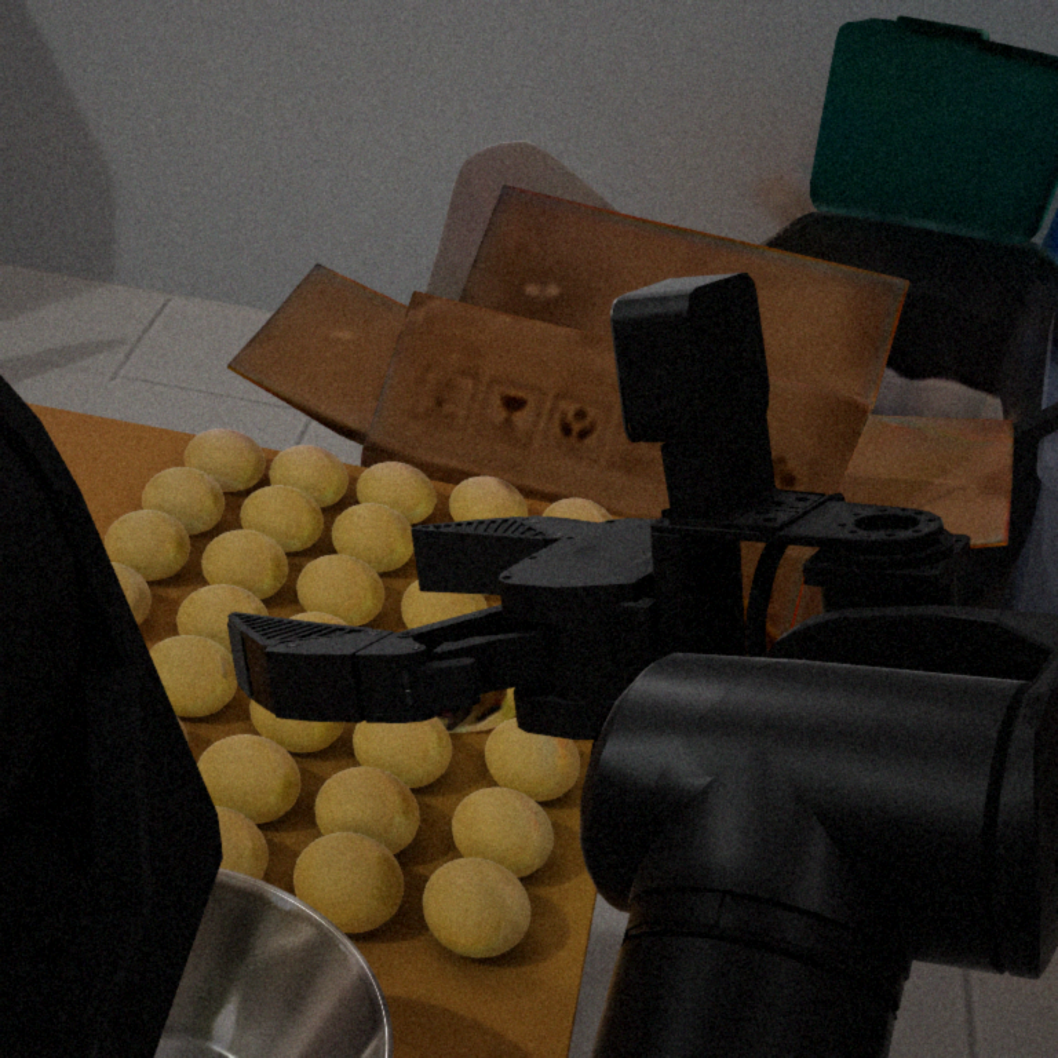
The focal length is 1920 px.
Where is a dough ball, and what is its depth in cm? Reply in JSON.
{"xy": [254, 569], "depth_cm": 108.3}
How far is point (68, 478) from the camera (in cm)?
28.3
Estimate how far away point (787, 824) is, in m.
0.491
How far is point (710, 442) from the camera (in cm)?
59.8
